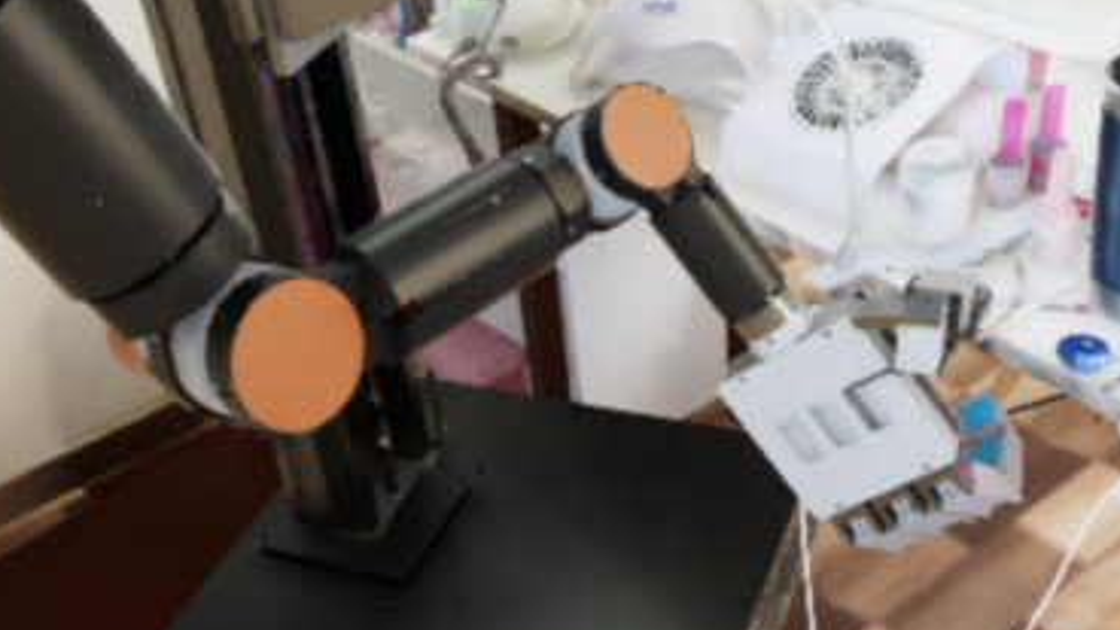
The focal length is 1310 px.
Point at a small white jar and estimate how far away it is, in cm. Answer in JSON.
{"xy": [941, 208], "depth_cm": 98.2}
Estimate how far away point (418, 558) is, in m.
1.371
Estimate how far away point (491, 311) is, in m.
2.310
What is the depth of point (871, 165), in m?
1.017
